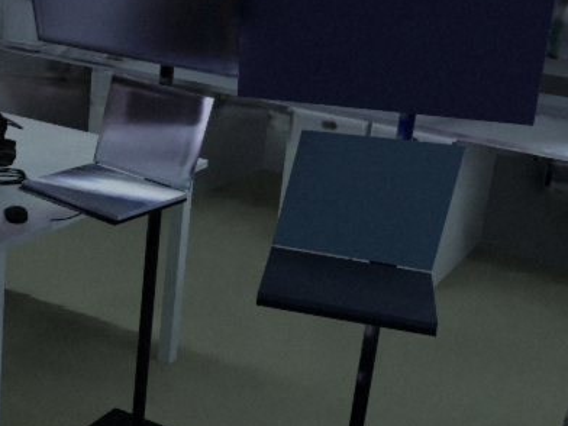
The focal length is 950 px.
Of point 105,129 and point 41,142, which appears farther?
point 41,142

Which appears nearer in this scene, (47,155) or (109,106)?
(109,106)

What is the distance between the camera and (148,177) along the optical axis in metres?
2.33

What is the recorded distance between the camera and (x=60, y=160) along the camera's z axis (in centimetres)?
298.8

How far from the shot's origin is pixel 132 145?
2357 mm

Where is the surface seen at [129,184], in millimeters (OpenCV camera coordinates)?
(-375, -68, 2285)

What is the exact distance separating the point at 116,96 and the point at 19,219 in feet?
1.29

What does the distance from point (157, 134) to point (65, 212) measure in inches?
14.80

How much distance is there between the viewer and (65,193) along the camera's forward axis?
7.180 ft

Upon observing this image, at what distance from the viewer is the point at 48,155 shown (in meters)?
3.02

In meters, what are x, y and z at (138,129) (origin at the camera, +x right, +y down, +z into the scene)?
(-0.364, -0.208, 2.348)

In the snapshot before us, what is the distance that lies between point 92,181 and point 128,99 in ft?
0.79

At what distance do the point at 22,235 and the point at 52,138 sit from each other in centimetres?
101.6

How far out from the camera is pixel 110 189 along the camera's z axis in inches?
88.31

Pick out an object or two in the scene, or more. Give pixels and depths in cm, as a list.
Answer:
- laptop (138,142): 234.7 cm

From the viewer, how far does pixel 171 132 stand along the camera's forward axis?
2.29 meters

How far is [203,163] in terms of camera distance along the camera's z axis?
125.25 inches
